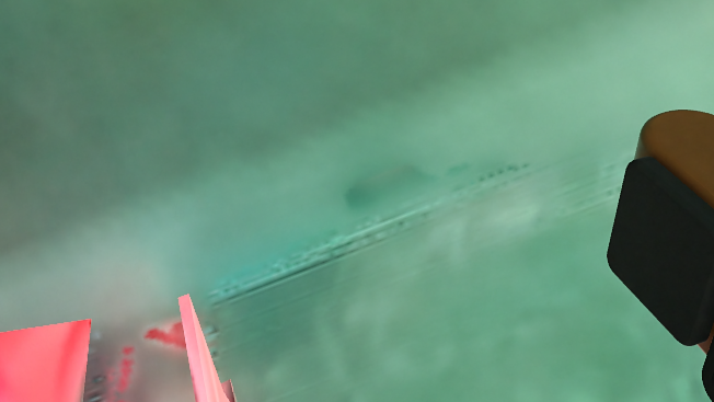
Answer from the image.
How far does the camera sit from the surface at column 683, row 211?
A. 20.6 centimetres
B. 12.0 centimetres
B
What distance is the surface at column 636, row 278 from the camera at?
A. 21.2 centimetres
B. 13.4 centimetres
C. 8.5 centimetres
B
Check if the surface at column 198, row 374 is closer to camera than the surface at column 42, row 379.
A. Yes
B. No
B
